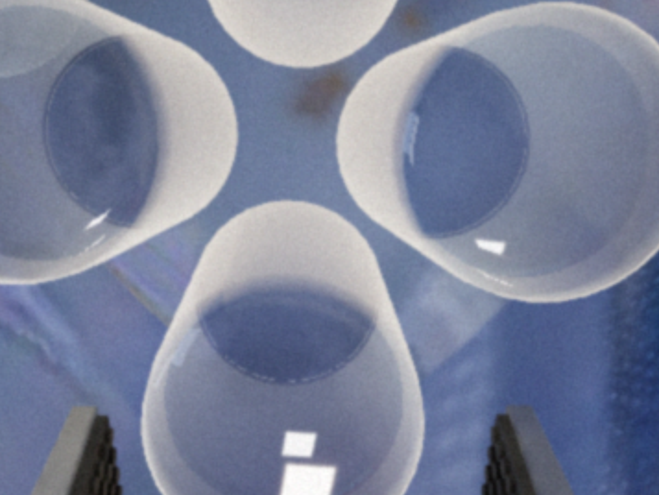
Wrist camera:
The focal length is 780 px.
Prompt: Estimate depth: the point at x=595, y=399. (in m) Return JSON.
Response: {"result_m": 0.204}

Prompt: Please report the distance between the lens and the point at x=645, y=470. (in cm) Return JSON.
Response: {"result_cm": 17.8}

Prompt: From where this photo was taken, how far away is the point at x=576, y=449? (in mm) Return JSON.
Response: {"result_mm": 196}

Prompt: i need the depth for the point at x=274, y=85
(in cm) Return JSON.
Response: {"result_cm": 25.5}

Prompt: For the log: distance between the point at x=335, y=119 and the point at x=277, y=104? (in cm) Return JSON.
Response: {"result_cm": 1.9}

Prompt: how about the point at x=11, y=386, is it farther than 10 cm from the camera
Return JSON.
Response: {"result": true}

